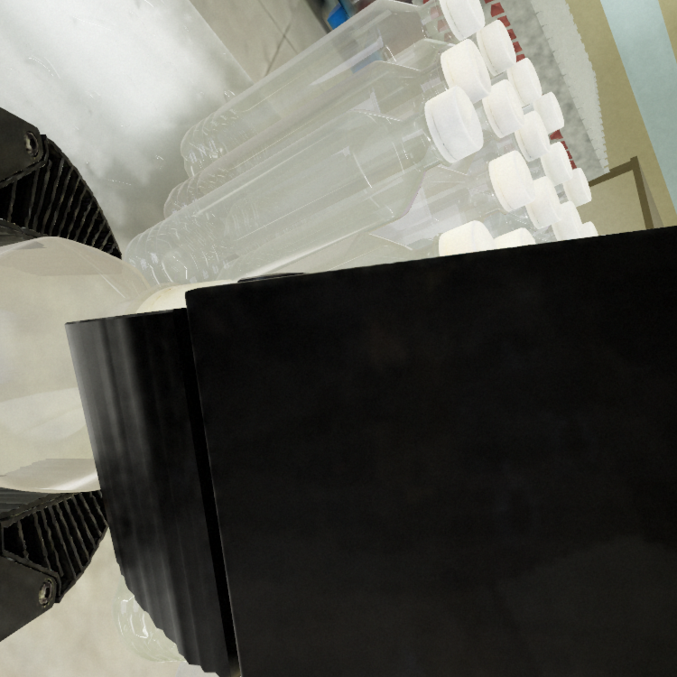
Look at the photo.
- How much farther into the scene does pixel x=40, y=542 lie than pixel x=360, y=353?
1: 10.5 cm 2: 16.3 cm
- 1
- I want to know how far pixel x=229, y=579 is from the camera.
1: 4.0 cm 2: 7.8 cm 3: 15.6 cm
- 1
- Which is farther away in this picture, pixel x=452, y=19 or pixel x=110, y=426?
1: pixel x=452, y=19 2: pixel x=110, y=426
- 1
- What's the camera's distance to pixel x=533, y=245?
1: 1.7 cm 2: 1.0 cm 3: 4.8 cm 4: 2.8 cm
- 4
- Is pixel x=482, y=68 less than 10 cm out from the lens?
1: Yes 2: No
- 2
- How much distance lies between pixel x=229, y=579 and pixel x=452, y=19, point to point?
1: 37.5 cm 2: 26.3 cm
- 1
